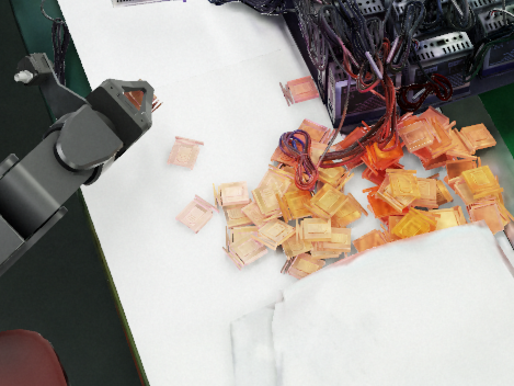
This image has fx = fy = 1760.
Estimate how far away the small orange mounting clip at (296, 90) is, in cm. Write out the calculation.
Real span ≈ 3.6 cm
Endpoints: (284, 94), (314, 85)
Span in pixels = √((314 − 284)² + (94 − 85)²) = 31 px
Distance = focal length × real span / span in pixels = 1760 × 3.6 / 31 = 204.4 cm
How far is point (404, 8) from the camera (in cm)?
188.2
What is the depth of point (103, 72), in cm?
197.7
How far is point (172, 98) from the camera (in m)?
1.949
